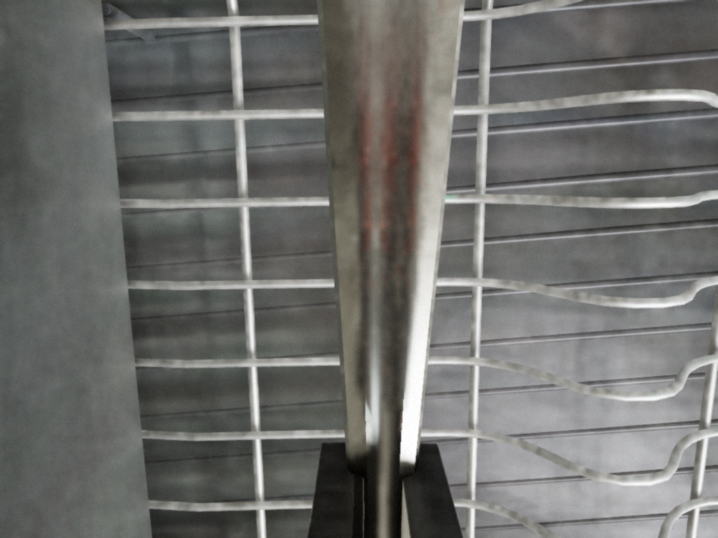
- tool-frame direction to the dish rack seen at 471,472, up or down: Down
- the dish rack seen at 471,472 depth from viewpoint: 21.1 cm
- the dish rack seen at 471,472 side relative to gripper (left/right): Right
